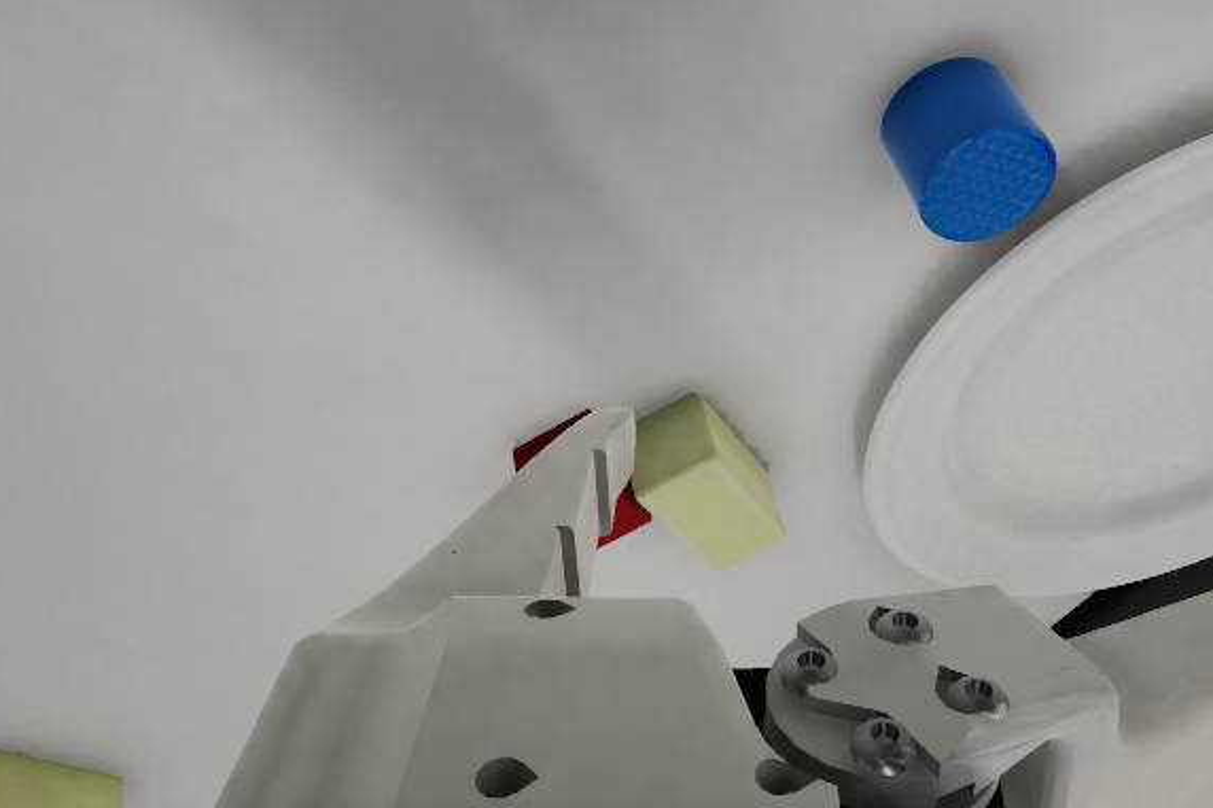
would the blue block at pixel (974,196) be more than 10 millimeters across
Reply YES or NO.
YES.
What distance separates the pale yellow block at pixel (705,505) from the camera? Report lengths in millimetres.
The camera is 263 millimeters from the pale yellow block at pixel (705,505).
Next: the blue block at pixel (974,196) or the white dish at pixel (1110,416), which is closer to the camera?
The blue block is closest.
